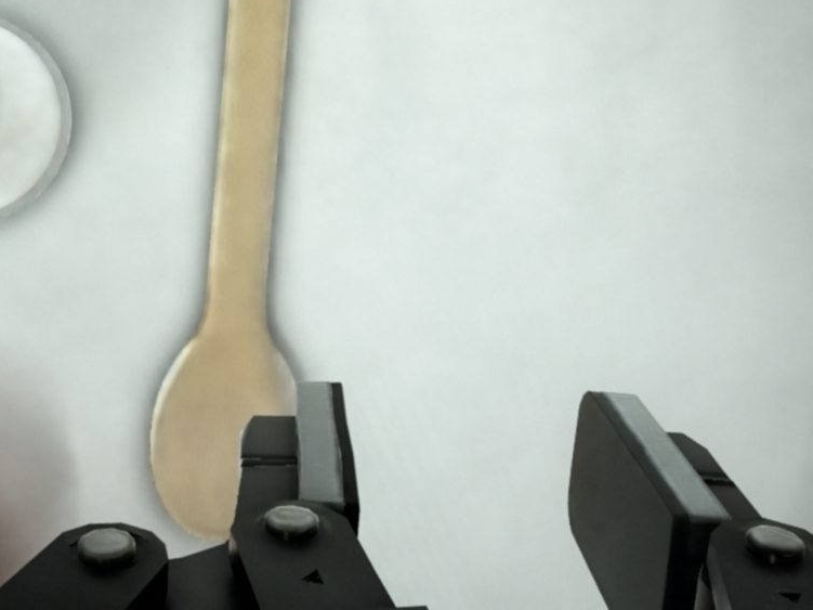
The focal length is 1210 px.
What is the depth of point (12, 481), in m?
0.271
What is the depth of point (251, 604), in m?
0.110
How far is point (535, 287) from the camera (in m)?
0.271
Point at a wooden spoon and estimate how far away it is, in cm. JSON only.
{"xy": [202, 479], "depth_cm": 26.8}
